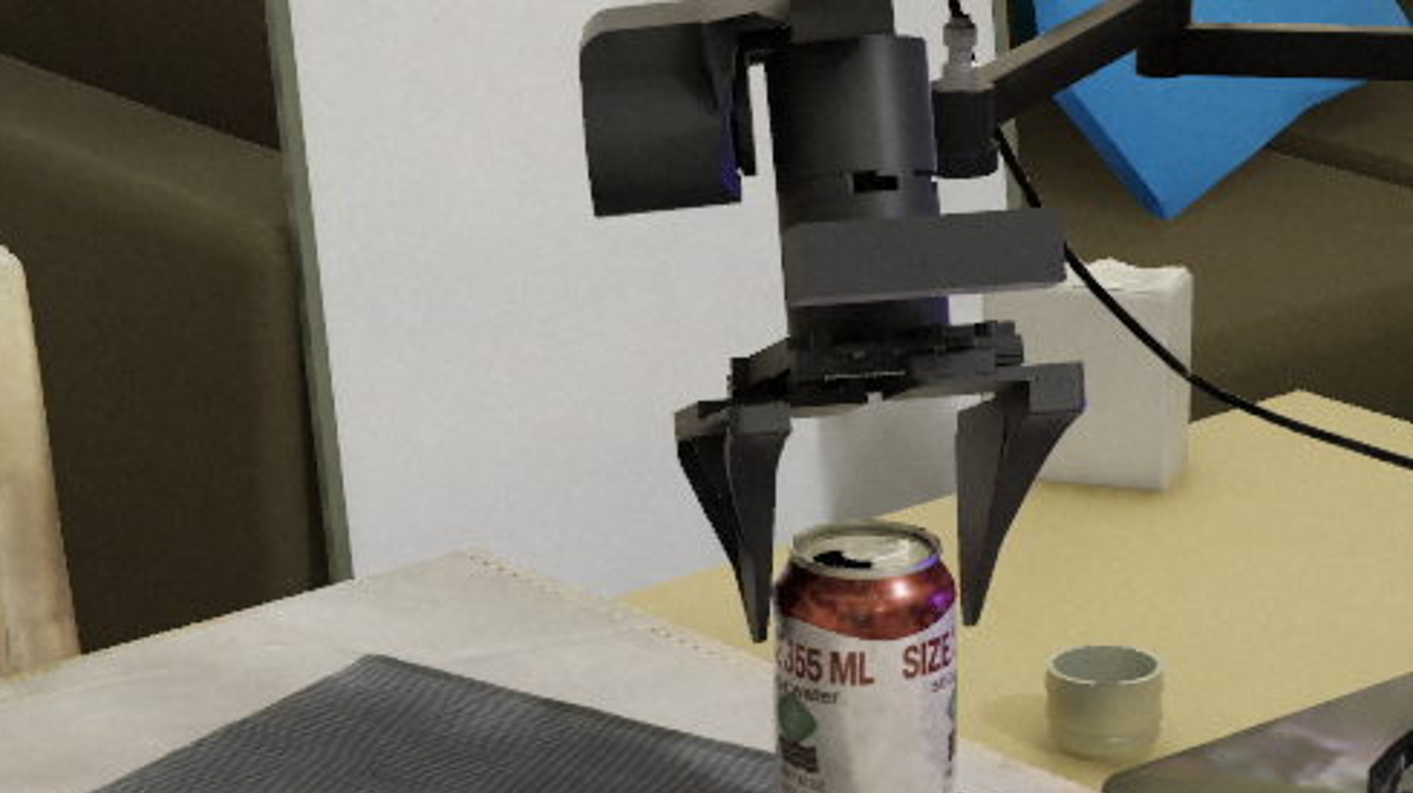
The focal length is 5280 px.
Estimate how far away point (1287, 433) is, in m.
3.33
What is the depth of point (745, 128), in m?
1.84
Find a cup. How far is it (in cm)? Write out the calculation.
Location: (1088, 719)
Edges: (1047, 702), (1162, 702)
Size in pixels = 1162 - 1047 = 115 px
Actual size: about 6.1 cm
Depth = focal length * actual size / size in pixels = 5280 * 6.1 / 115 = 280.1 cm
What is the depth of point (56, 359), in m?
3.39
